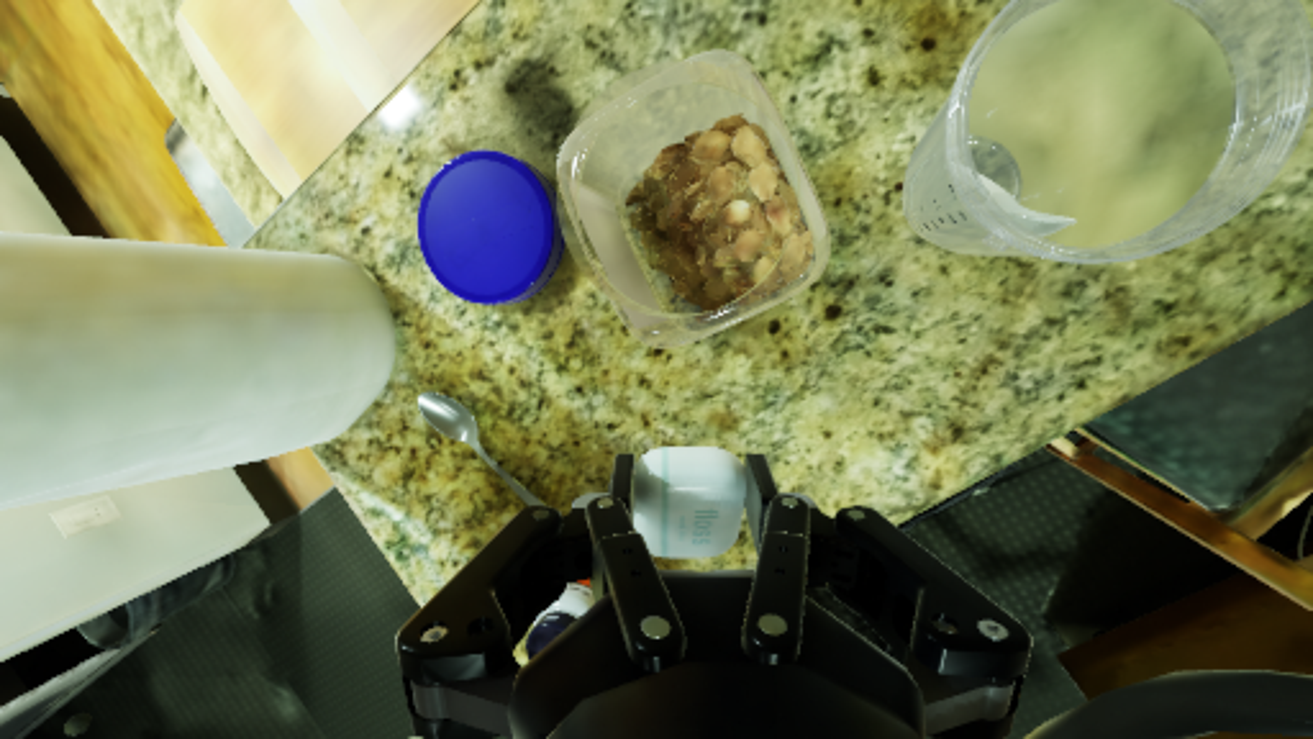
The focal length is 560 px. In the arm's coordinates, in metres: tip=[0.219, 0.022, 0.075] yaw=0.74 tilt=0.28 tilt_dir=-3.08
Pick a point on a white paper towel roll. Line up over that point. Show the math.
White paper towel roll: at (83, 347)
Going straight down, the gripper lands at: (690, 469)
Error right in the picture ≈ -0.284 m
Error up in the picture ≈ 0.042 m
Picture right, in the arm's axes = (cos(yaw), sin(yaw)) = (cos(0.74), sin(0.74)) = (0.738, 0.674)
Picture up, in the arm's axes = (-sin(yaw), cos(yaw)) = (-0.674, 0.738)
Move = error right · picture right + error up · picture up = -0.284 · (0.738, 0.674) + 0.042 · (-0.674, 0.738) = (-0.238, -0.160) m
New position = tip + move = (0.219, 0.022) + (-0.238, -0.160) = (-0.019, -0.138) m
Length of the move = √((-0.238)² + (-0.160)²) = 0.287 m
Lined up before moving (within 0.02 m)? 0.287 ≥ 0.02, so no
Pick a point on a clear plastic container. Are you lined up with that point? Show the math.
Clear plastic container: at (632, 180)
Going straight down, the gripper lands at: (690, 469)
Error right in the picture ≈ -0.076 m
Error up in the picture ≈ 0.147 m
Picture right, in the arm's axes = (cos(yaw), sin(yaw)) = (cos(0.74), sin(0.74)) = (0.738, 0.674)
Picture up, in the arm's axes = (-sin(yaw), cos(yaw)) = (-0.674, 0.738)
Move = error right · picture right + error up · picture up = -0.076 · (0.738, 0.674) + 0.147 · (-0.674, 0.738) = (-0.155, 0.057) m
New position = tip + move = (0.219, 0.022) + (-0.155, 0.057) = (0.064, 0.079) m
Length of the move = √((-0.155)² + 0.057²) = 0.165 m
Lined up (within 0.02 m)? 0.165 ≥ 0.02, so no
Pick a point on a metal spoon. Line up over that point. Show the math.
Metal spoon: at (434, 409)
Going straight down, the gripper lands at: (690, 469)
Error right in the picture ≈ -0.245 m
Error up in the picture ≈ -0.030 m (measured parallel to the ground, though from here the point appears above the landing spot)
Picture right, in the arm's axes = (cos(yaw), sin(yaw)) = (cos(0.74), sin(0.74)) = (0.738, 0.674)
Picture up, in the arm's axes = (-sin(yaw), cos(yaw)) = (-0.674, 0.738)
Move = error right · picture right + error up · picture up = -0.245 · (0.738, 0.674) + (-0.030) · (-0.674, 0.738) = (-0.161, -0.187) m
New position = tip + move = (0.219, 0.022) + (-0.161, -0.187) = (0.058, -0.165) m
Length of the move = √((-0.161)² + (-0.187)²) = 0.247 m
Lined up before moving (within 0.02 m)? 0.247 ≥ 0.02, so no
